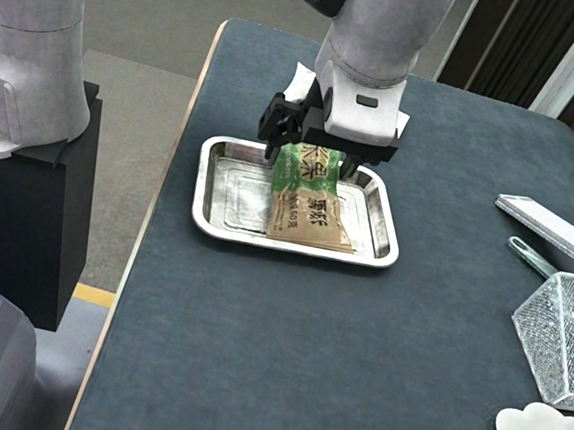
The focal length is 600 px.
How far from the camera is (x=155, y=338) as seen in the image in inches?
22.02

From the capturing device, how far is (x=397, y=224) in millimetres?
778

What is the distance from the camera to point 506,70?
1427 mm

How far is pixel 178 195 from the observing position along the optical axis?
70.1 cm

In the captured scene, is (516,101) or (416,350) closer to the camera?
(416,350)

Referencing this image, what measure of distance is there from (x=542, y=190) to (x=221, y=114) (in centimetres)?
51.2

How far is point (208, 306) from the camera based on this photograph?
1.973 ft

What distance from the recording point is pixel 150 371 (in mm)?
535

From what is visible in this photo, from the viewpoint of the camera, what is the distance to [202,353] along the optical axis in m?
0.562

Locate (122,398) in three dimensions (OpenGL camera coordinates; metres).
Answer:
(-0.137, -0.154, -0.510)

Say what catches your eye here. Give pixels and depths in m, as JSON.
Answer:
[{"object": "white wire mesh basket", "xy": [560, 325], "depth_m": 0.645}]

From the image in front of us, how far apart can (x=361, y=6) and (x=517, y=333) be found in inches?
16.61

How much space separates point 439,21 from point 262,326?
330 millimetres

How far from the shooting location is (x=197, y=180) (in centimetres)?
69.6

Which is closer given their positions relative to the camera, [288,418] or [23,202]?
[288,418]

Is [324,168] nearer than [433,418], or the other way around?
[433,418]

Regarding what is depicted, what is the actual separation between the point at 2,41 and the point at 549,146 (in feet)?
2.866

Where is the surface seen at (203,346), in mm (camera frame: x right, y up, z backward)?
(-78, -123, -568)
